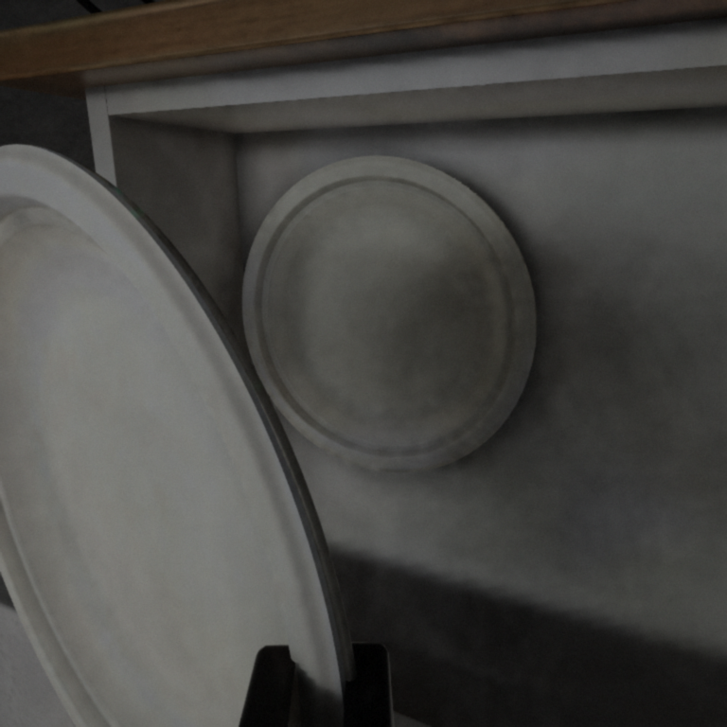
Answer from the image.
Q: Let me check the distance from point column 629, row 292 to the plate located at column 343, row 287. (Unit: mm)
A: approximately 154 mm
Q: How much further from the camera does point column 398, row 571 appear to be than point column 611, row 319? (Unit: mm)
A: approximately 96 mm
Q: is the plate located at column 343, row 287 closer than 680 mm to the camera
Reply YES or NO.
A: YES
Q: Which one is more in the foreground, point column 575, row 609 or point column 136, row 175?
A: point column 136, row 175
